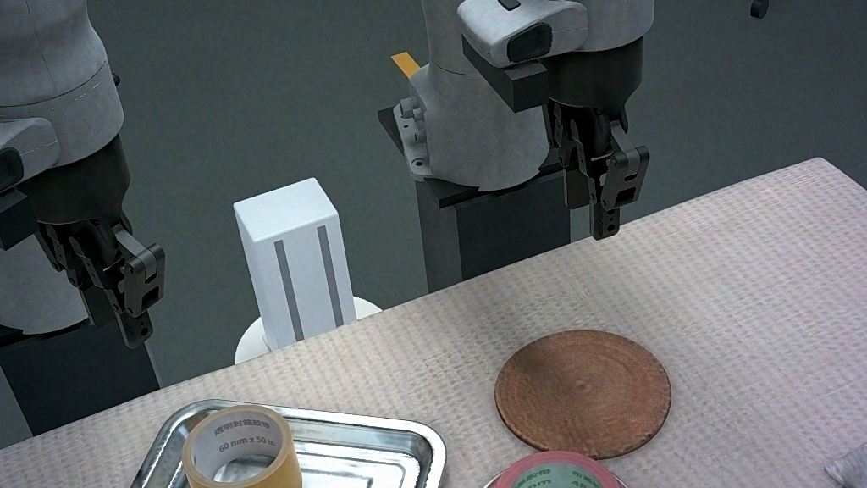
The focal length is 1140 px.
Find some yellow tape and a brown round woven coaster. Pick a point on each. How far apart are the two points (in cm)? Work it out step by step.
Yellow tape: at (252, 421), depth ≈ 97.5 cm
Brown round woven coaster: at (560, 404), depth ≈ 101.3 cm
Gap in the image plane ≈ 26.8 cm
Depth gap = 101.3 − 97.5 = 3.8 cm
Distance = √(gap in the image plane² + depth gap²) = √(26.8² + 3.8²) = 27.1 cm
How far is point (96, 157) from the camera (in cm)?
71.3
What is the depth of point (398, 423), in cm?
99.6
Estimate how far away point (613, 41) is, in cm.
74.7
